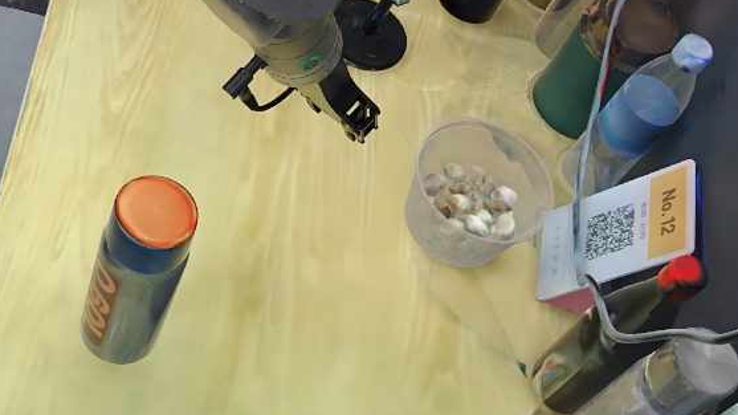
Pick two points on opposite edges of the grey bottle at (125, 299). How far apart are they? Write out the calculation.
Physical size ≈ 6.5 cm
Opposite edges: (88, 287), (167, 314)
Size in pixels = √((167 - 88)² + (314 - 287)²) = 83 px
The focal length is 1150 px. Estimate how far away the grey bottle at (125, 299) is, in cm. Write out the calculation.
Distance = focal length × physical size / size in pixels = 1150 × 6.5 / 83 = 90.1 cm
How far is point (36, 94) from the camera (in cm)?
108.1
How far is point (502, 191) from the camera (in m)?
1.118
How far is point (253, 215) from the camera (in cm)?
108.4
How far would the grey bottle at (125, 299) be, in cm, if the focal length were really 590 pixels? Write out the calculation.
Distance = focal length × physical size / size in pixels = 590 × 6.5 / 83 = 46.2 cm
